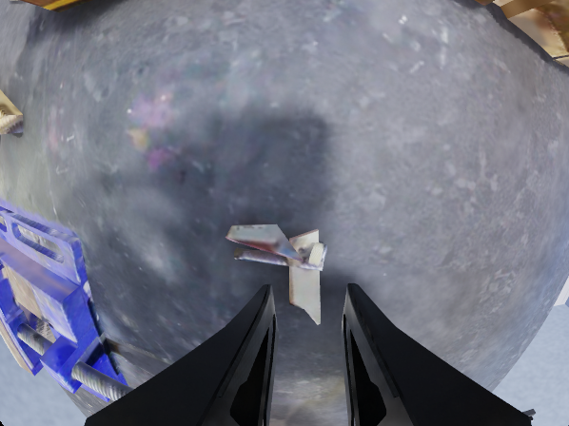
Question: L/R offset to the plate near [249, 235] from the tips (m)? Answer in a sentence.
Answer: To line the gripper up with the plate near [249, 235], it needs to move 0.022m to the left.

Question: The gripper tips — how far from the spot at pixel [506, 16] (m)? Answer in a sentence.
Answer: The Euclidean distance from the gripper fingertips to the spot at pixel [506, 16] is 0.159m.

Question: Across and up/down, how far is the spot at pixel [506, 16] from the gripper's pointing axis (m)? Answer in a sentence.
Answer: The sideways and vertical offset from the gripper's axis to the spot at pixel [506, 16] is 0.093m to the right and 0.126m up.

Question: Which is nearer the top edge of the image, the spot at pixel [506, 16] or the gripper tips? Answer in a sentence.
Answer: The spot at pixel [506, 16] is nearer the top of the image than the gripper tips.

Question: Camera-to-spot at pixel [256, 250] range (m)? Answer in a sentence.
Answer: The spot at pixel [256, 250] appears at a camera distance of 0.095m.

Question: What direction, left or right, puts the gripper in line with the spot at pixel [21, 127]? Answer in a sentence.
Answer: Relative to the end effector, the spot at pixel [21, 127] falls on the left.

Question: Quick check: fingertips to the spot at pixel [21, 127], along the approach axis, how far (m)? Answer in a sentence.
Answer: The forward distance from the fingertips along the tool axis to the spot at pixel [21, 127] is 0.020m.

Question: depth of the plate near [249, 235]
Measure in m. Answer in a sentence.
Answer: From where the picture was taken, the plate near [249, 235] is about 0.091m away.

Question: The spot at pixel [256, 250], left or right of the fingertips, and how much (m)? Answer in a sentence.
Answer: To line the gripper up with the spot at pixel [256, 250], it needs to move 0.020m to the left.

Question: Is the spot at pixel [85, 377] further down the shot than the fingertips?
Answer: Yes.

